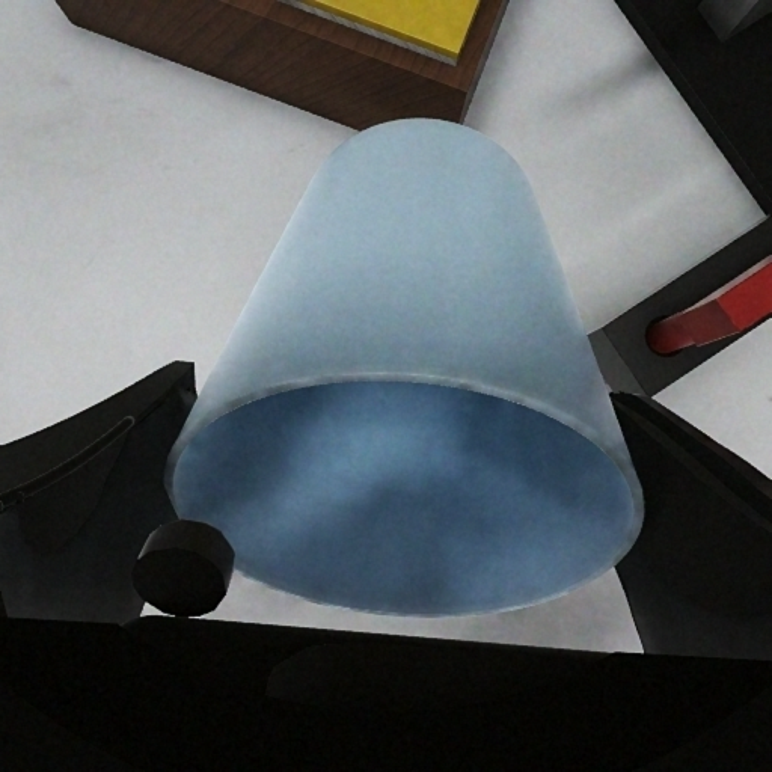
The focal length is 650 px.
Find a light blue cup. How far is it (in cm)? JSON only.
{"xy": [422, 433], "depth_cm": 15.6}
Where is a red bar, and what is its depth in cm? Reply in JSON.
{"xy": [698, 320], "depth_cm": 15.4}
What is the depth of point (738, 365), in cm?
20.6
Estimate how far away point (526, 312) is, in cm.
9.2
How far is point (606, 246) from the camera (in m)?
0.209
